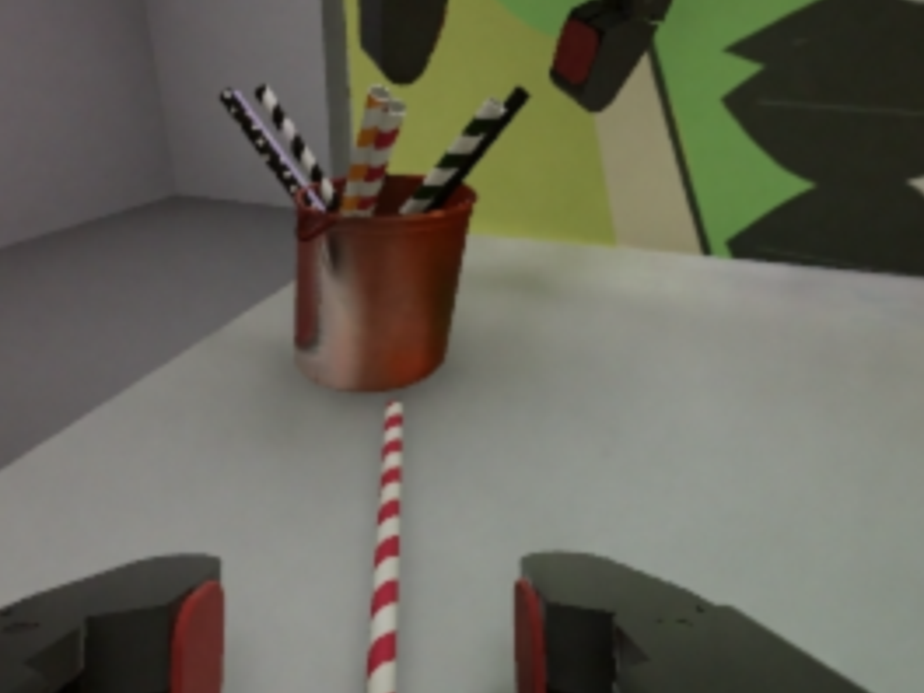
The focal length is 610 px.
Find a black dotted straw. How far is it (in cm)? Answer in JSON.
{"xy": [271, 159], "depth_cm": 35.1}
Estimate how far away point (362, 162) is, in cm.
27.2
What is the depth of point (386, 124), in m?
0.250
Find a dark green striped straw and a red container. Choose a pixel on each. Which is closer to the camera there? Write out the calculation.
Dark green striped straw: pixel (484, 117), depth ≈ 27.1 cm
Red container: pixel (351, 309), depth ≈ 32.5 cm
Comparison: 27.1 < 32.5
Closer to the camera: dark green striped straw
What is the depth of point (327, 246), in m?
0.316
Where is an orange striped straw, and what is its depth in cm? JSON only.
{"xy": [372, 117], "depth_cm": 25.1}
